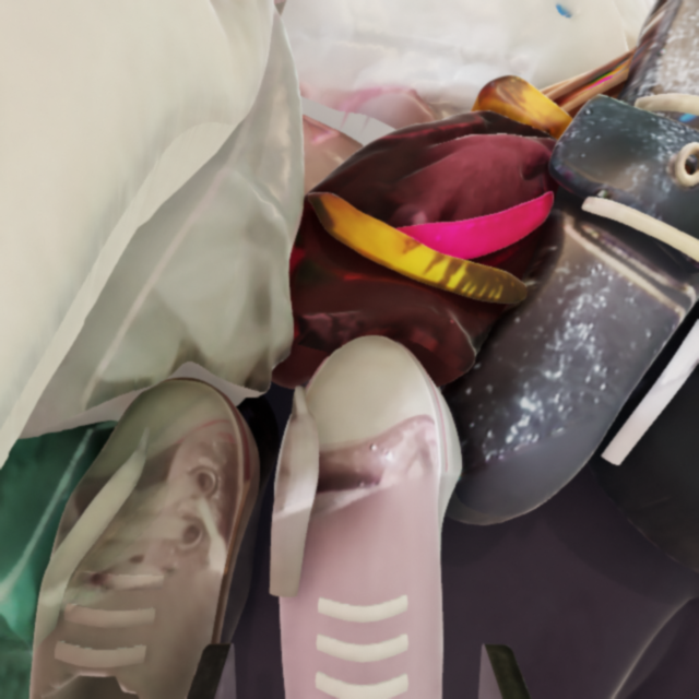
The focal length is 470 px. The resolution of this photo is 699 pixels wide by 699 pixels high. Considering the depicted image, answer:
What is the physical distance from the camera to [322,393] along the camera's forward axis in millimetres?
136

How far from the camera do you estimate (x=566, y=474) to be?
0.150 metres

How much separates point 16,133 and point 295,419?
0.284ft

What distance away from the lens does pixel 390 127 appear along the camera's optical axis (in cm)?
20.2

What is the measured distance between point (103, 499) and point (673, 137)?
18.6cm

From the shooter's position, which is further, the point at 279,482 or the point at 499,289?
the point at 499,289

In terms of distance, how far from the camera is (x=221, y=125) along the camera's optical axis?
11.6 centimetres

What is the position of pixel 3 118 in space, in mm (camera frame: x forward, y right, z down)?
(73, -54, -36)

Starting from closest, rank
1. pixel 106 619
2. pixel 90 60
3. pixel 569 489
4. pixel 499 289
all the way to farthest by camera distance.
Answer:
1. pixel 90 60
2. pixel 106 619
3. pixel 499 289
4. pixel 569 489

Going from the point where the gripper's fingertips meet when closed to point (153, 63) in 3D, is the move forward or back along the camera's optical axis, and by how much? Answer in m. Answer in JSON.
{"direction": "back", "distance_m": 0.045}

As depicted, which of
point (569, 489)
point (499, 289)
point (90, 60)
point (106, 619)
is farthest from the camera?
point (569, 489)

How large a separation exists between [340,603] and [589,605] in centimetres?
17.0

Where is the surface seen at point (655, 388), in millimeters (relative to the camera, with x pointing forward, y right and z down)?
(139, 90, 11)

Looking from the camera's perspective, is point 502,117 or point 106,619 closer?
point 106,619

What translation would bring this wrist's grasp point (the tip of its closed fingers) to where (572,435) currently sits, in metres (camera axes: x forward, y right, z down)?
(0.019, 0.068, -0.057)

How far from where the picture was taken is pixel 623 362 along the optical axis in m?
0.143

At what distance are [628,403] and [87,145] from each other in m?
0.160

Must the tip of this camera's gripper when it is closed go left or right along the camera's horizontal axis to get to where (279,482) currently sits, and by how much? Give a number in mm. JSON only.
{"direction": "left", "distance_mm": 20}

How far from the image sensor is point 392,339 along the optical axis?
0.465 ft

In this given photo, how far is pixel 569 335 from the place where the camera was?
14.5 centimetres

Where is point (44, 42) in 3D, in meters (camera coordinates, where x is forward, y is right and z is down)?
(0.072, -0.047, -0.047)

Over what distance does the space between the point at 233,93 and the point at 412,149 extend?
2.40 inches

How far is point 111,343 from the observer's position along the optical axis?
0.149 metres

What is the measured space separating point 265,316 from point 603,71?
145 mm

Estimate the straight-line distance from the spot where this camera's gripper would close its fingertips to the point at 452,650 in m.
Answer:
0.130

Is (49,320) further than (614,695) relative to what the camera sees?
No

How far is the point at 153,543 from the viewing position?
13.2 centimetres
